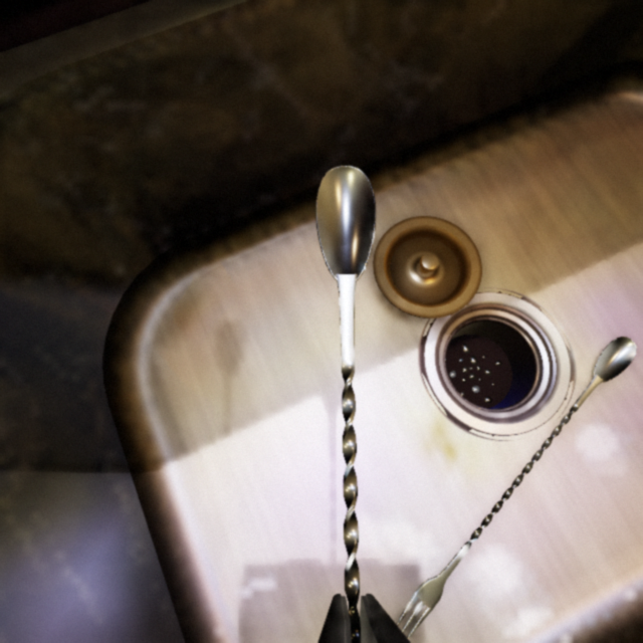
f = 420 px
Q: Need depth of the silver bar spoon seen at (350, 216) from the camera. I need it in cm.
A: Around 14.0 centimetres.
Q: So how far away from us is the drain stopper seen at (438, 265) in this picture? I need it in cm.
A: Approximately 32.5 centimetres.
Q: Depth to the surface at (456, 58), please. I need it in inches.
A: 10.6 inches from the camera.
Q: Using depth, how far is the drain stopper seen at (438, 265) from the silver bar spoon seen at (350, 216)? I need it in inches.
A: They're about 8.0 inches apart.
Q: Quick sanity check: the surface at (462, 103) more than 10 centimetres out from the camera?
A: Yes.
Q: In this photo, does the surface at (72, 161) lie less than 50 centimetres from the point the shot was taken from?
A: Yes.
